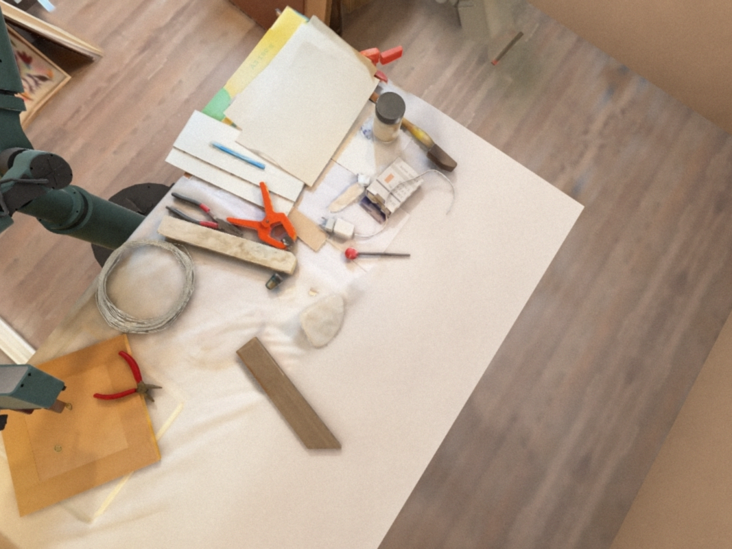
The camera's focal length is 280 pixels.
Is pixel 208,143 out past 20 in from the camera? (Y/N)

Y.

Need depth of the red handled pliers at 143,386 from the camera. In inches, please. No need to be exact.

~22 in.

Depth estimate for the printed white box at 373,210, please. In inches, please. No need to be exact.

~26 in.

What depth would a depth sensor at the camera report for the white paper sheets at 295,141 in inches? No need to be exact.

~26 in.

How far from the camera would you say the white board strips at 220,134 is in inches? No need to be exact.

~26 in.

60 in: is pixel 368,256 farther than that from the camera? (Y/N)

N.

Report the point-to-point distance between the white board strips at 220,134 and the red handled pliers at 143,386. In inches, please. No need to be exact.

~23 in.

